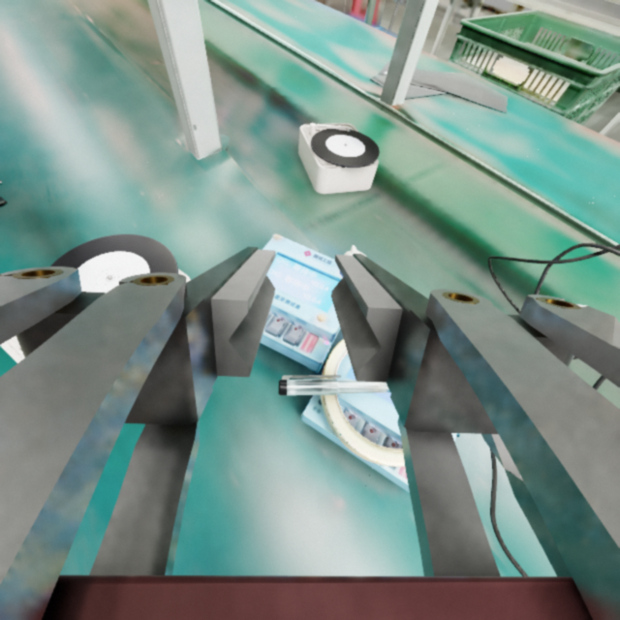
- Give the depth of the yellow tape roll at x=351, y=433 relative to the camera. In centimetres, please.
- About 16.7 cm.
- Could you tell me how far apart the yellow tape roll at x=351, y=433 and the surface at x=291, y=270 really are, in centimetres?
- Looks like 14.9 cm.
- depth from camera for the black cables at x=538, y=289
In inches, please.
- 8.8 in from the camera.
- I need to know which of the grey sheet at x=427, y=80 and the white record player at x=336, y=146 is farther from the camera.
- The grey sheet, I'd say.
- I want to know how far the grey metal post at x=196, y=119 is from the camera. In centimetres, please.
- 35.7 cm, roughly.
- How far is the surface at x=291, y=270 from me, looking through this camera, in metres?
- About 0.249 m from the camera.
